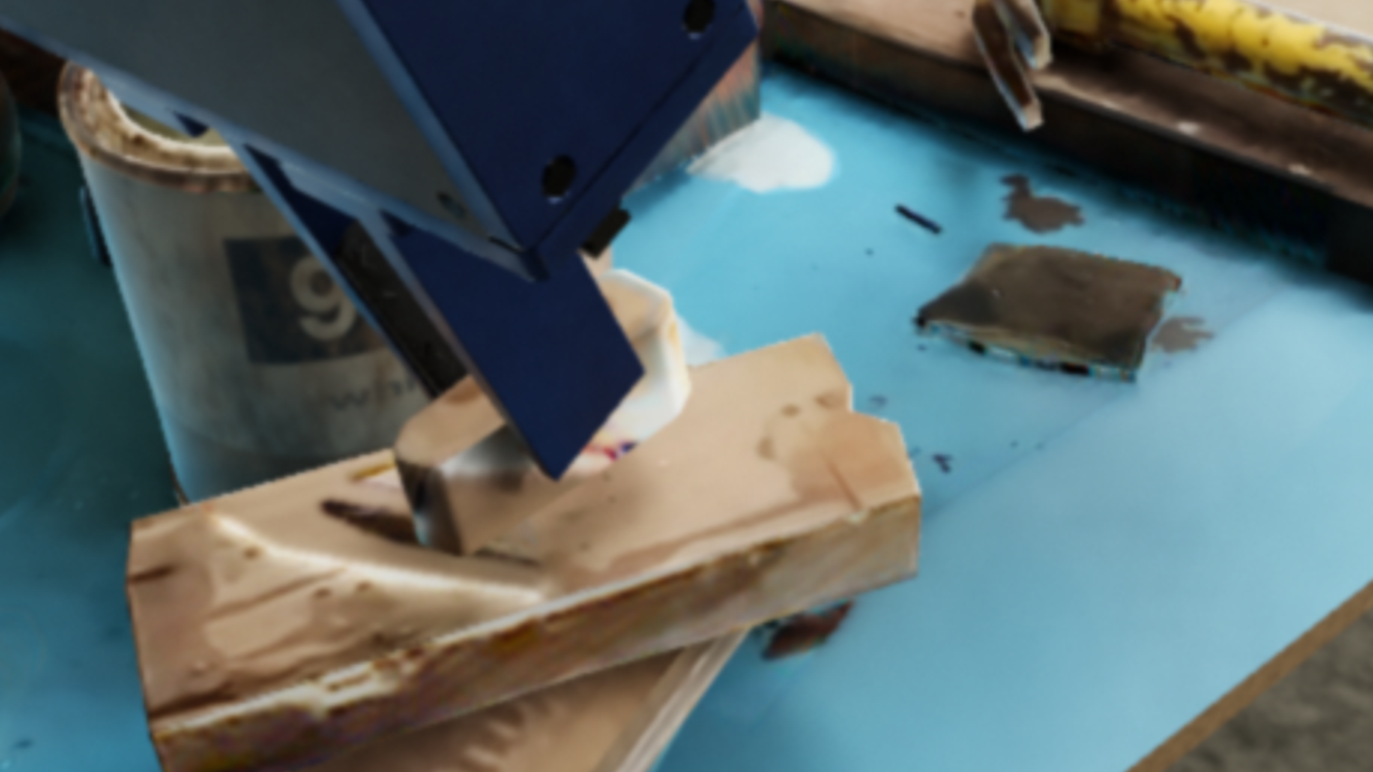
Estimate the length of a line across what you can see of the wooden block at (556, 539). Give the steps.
Actual size ≈ 15.6 cm
Endpoints: (137, 671), (900, 432)
Apparent size = √((900 − 137)² + (671 − 432)²) = 800 px
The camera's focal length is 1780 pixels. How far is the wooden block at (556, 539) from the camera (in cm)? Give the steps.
Depth = focal length × actual size ÷ apparent size = 1780 × 15.6 ÷ 800 = 34.7 cm
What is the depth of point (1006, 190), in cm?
55.0
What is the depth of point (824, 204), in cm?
55.5
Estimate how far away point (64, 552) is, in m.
0.469
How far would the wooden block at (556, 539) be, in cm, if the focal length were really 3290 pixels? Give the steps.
Depth = focal length × actual size ÷ apparent size = 3290 × 15.6 ÷ 800 = 64.2 cm
